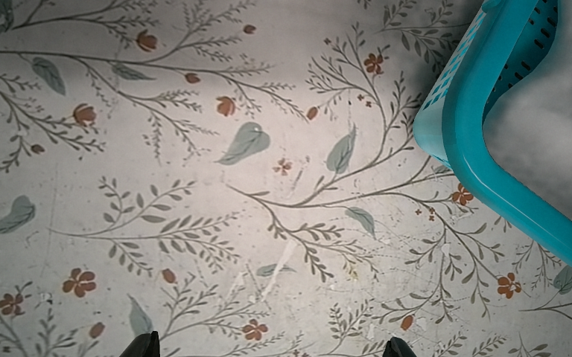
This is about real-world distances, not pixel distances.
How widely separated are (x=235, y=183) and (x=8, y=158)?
12.2 centimetres

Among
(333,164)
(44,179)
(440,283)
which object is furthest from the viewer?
(440,283)

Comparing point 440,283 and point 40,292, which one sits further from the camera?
point 440,283

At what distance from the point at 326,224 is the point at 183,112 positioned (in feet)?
0.363

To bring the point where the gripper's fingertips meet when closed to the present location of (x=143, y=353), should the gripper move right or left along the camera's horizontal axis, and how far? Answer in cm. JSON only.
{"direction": "left", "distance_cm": 2.7}

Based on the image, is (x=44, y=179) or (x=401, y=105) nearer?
(x=44, y=179)

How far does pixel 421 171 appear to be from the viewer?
10.78 inches

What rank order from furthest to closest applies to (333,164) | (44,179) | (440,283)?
(440,283) → (333,164) → (44,179)

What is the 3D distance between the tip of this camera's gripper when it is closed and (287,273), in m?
0.161

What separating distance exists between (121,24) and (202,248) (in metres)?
0.135

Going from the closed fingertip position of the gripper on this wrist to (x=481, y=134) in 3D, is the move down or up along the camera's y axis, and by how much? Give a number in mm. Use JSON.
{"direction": "up", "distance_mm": 60}

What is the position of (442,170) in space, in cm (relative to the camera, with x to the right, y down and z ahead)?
(10.5, -0.5, 27.7)

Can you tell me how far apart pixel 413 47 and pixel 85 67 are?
19.8cm

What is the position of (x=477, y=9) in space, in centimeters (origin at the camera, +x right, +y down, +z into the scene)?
(12.7, -11.3, 27.5)

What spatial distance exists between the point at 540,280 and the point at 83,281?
0.305 m

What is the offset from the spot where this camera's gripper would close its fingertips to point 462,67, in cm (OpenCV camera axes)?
(7.2, -8.6, 6.1)

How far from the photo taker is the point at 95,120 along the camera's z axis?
0.756 feet

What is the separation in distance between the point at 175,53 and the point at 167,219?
96 mm

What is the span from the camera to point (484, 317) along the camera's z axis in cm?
29.1

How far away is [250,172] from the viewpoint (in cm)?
25.0

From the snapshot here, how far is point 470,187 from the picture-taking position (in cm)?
16.2

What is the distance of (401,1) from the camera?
0.865ft

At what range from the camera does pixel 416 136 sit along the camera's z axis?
255mm

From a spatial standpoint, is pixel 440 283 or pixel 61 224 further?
pixel 440 283

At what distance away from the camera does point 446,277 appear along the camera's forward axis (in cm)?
28.2

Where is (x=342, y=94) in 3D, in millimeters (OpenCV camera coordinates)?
(36, -53, 259)

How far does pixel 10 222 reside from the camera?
224 millimetres
